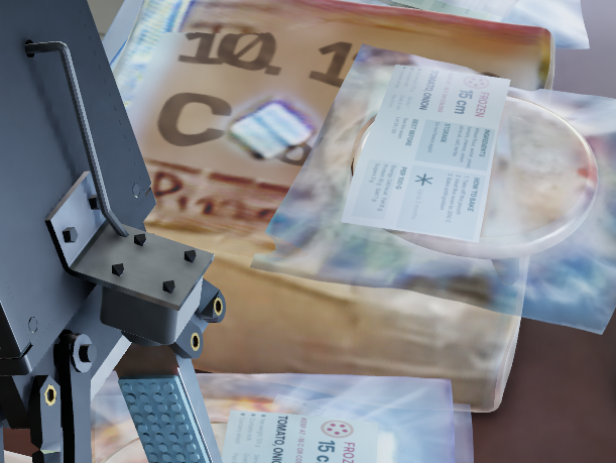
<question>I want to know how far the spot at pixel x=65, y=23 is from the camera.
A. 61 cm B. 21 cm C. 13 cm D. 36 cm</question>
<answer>A</answer>
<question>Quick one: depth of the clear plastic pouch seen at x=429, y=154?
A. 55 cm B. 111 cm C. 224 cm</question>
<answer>B</answer>
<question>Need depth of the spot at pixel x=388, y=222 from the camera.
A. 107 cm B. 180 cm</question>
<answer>A</answer>
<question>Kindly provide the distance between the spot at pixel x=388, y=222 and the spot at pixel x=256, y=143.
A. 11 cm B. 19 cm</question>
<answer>A</answer>
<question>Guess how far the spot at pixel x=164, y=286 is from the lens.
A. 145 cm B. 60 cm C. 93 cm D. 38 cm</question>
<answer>B</answer>
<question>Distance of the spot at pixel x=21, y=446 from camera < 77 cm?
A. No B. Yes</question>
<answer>A</answer>
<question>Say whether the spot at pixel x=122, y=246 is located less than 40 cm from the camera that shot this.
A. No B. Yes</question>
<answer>A</answer>
